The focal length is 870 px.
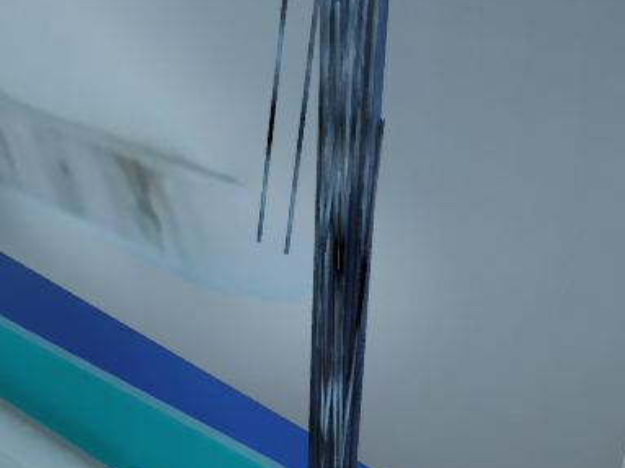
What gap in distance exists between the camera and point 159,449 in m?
0.221

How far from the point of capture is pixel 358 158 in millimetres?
135

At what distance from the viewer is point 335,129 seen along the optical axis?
0.427ft

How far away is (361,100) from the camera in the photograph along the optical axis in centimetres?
13.1

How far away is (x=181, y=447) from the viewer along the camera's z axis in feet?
0.691

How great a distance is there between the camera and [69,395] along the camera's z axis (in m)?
0.240

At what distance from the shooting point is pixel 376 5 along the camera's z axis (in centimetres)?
12.1
